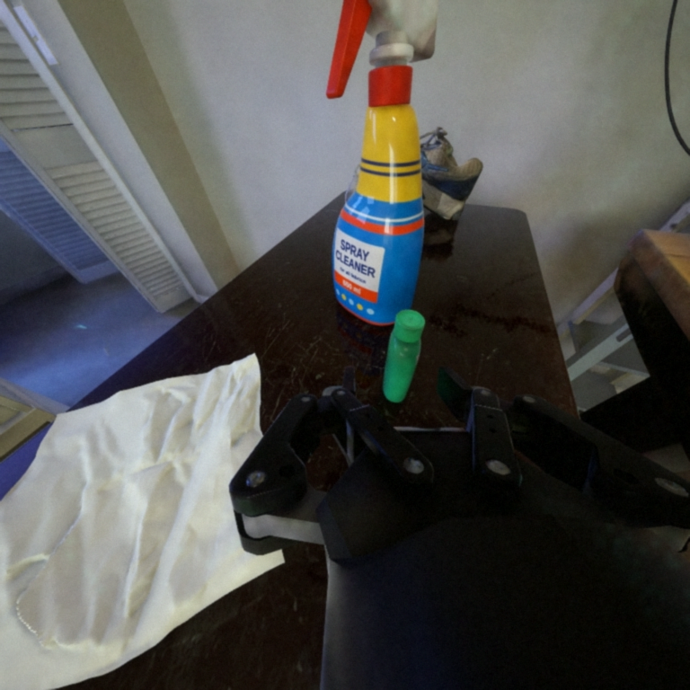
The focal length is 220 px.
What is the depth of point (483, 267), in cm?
38.1
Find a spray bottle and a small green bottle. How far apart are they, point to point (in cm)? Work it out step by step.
Spray bottle: at (391, 221), depth ~ 19.9 cm
Small green bottle: at (403, 353), depth ~ 17.1 cm
Offset in the image plane ~ 11.8 cm
Depth offset = 19.9 - 17.1 = 2.8 cm
Straight-line distance = sqrt(offset in the image plane**2 + depth offset**2) = sqrt(11.8**2 + 2.8**2) = 12.1 cm
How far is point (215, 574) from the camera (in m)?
0.147
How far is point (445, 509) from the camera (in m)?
0.061
